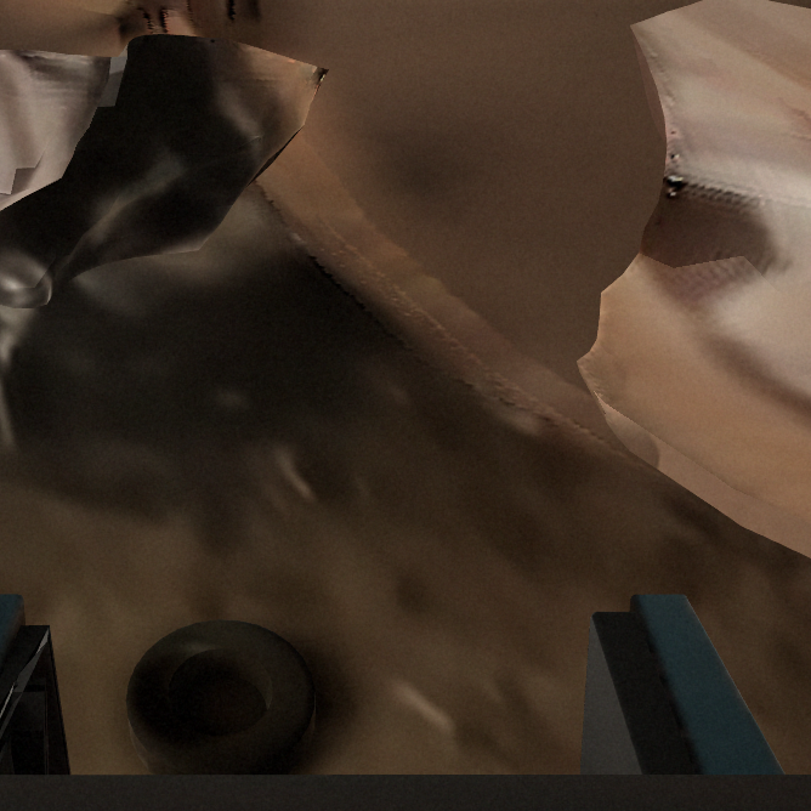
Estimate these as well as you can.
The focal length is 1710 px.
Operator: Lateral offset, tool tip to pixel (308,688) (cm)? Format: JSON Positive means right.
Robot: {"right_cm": -0.2}
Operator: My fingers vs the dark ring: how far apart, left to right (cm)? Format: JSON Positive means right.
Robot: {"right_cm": -1.3}
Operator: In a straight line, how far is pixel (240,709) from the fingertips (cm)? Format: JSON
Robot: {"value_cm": 13.2}
